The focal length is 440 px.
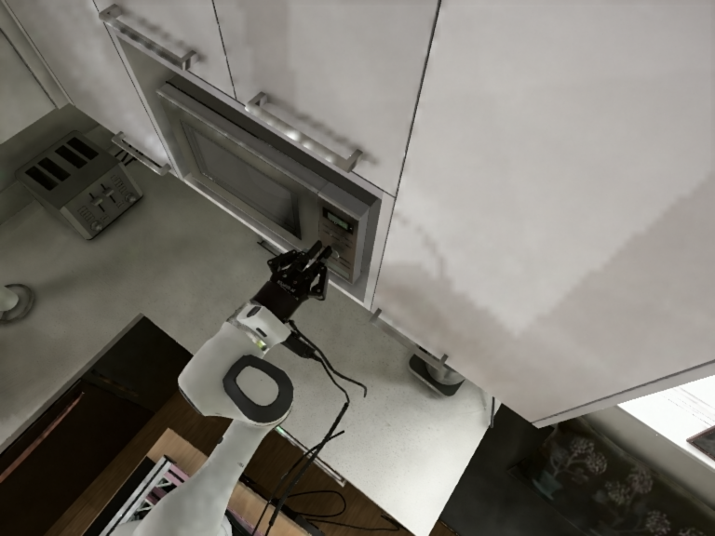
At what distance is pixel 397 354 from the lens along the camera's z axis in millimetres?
1440

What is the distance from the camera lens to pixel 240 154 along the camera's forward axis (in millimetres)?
813

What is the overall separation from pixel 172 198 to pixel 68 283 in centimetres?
45.5

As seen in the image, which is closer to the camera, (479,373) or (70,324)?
(479,373)

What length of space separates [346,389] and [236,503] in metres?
0.469

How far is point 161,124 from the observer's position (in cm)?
92.9

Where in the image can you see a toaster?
[99,184]

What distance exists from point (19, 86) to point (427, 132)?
1.130 m

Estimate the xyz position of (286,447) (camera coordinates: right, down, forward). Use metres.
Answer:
(-0.346, 0.869, 2.136)

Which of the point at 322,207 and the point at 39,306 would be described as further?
the point at 39,306

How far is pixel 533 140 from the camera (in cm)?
39.6

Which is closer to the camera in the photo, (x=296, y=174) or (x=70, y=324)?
(x=296, y=174)

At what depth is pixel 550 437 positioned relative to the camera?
1549mm

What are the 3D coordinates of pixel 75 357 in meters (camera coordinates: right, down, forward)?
(-0.879, 0.281, 1.375)

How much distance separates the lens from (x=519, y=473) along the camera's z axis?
1.619m

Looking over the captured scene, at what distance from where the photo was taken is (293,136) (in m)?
0.572

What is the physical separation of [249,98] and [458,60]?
13.93 inches

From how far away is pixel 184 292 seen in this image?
4.903 feet
